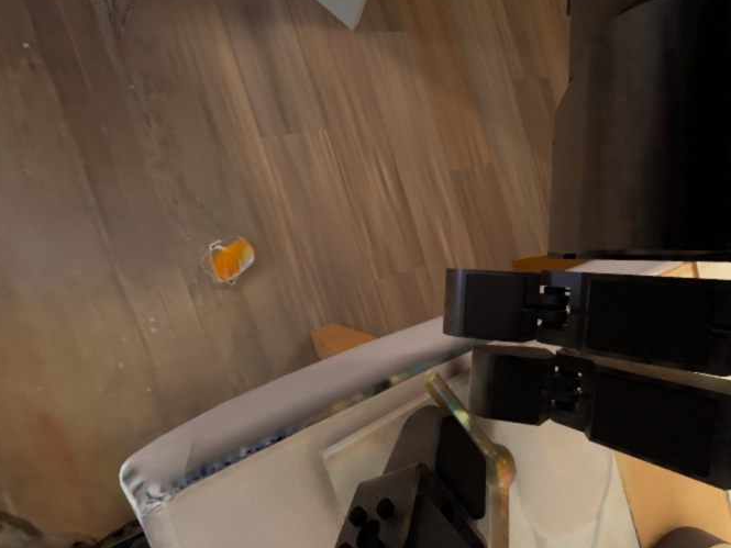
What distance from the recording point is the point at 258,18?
1058 millimetres

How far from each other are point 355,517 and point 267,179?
1.030 m

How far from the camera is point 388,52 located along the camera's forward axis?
1.147 meters

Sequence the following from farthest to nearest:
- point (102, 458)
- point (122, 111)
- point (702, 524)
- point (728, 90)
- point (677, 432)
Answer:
point (122, 111)
point (102, 458)
point (702, 524)
point (677, 432)
point (728, 90)

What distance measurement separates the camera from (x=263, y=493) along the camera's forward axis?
0.130 m

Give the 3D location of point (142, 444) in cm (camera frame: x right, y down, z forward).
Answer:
(-51.1, 41.0, 91.5)

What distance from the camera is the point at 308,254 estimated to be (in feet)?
3.409

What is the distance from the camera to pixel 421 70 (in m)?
1.171

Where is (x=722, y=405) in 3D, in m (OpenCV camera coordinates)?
(0.092, 0.034, 0.075)

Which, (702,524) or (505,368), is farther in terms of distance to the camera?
(702,524)

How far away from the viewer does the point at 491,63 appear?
124.4cm

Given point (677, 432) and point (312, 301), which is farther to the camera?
point (312, 301)

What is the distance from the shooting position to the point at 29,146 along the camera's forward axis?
916 mm

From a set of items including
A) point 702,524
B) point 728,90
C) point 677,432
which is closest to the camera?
point 728,90

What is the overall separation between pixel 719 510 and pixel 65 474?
1156 mm

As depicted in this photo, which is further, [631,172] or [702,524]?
[702,524]

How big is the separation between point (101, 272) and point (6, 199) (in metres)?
0.229

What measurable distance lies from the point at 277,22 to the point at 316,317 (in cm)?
84.7

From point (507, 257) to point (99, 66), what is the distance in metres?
1.242

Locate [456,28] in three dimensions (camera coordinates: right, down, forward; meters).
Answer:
(0.340, -0.858, 1.217)

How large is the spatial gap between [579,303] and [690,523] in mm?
206

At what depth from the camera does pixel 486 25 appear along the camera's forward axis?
1.249 m

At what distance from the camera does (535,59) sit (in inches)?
51.05
